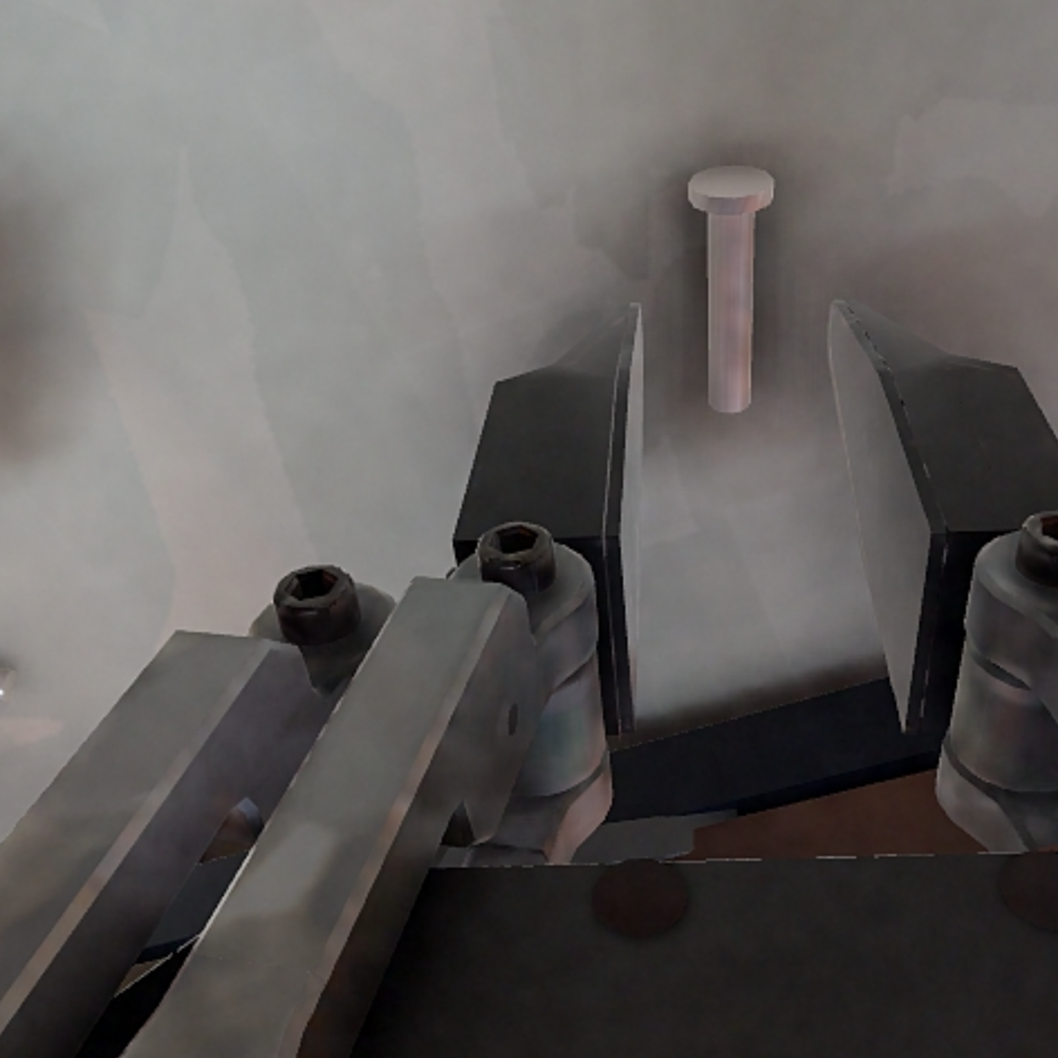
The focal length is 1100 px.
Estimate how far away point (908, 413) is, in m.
0.093
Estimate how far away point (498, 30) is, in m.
0.124
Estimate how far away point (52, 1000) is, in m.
0.045
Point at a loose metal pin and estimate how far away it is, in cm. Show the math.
Position in the image: (725, 209)
Edges: (730, 166), (730, 412)
Size in the image = 412 - 166 = 246 px
True size ~ 3.1 cm
Distance from the camera = focal length * true size / size in the image = 1100 * 3.1 / 246 = 13.9 cm
